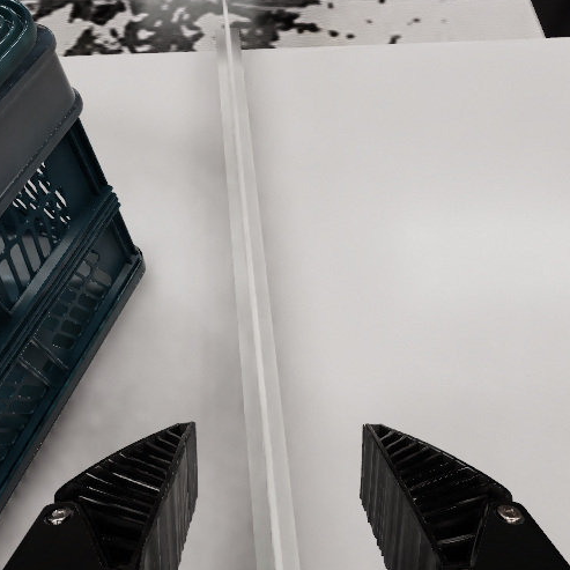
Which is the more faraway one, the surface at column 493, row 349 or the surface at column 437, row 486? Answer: surface at column 493, row 349
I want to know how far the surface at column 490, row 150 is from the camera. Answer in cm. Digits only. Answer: 38.2
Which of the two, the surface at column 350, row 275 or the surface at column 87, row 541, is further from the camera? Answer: surface at column 350, row 275
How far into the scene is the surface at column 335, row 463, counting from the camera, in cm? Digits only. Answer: 25.9
